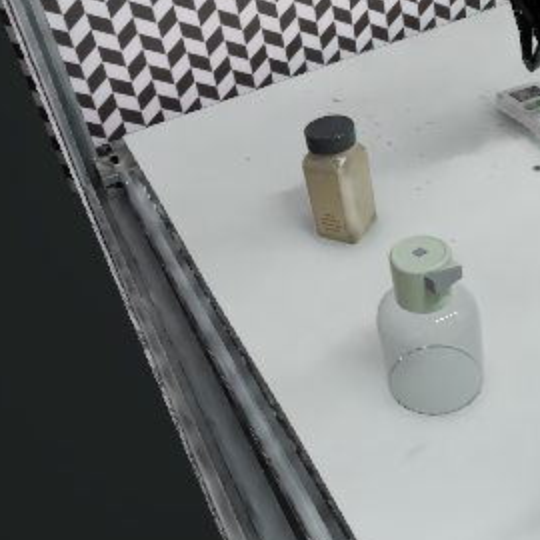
1. checking depth order, the green lidded container at pixel (435, 365) or the black lidded jar at pixel (345, 207) nearer the camera?
green lidded container
2. Estimate the distance that separates the spot at (461, 217) and the spot at (357, 507). Use cm. Just the number.
30.3
3. Under 46 cm from the camera, the spot at (461, 217)?
no
4. Hey, which is nearer the camera, the spot at (371, 441) or the spot at (507, 531)?
spot at (507, 531)
5. The spot at (357, 507) vs the spot at (121, 237): is the first one farther from the camera?
no
